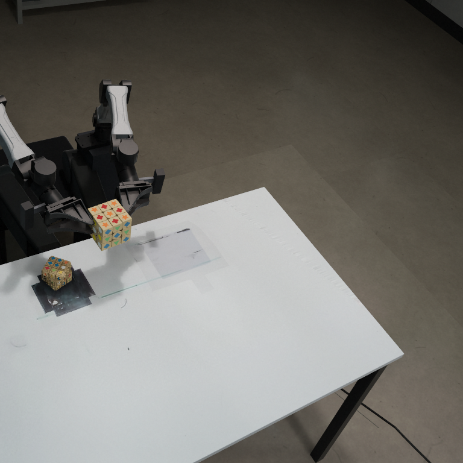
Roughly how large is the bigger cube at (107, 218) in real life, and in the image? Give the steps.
Real size ~ 12.2 cm
Edges: (102, 203), (117, 244)
Size in pixels = sqrt((117 - 102)**2 + (244 - 203)**2) = 44 px
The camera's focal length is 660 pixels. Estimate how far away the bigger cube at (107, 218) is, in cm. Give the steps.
Depth = focal length * real size / size in pixels = 660 * 12.2 / 44 = 183.0 cm
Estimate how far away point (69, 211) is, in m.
1.78
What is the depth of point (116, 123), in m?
2.01
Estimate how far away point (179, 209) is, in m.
3.25
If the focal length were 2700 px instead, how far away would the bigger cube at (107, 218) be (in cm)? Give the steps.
Depth = focal length * real size / size in pixels = 2700 * 12.2 / 44 = 748.6 cm
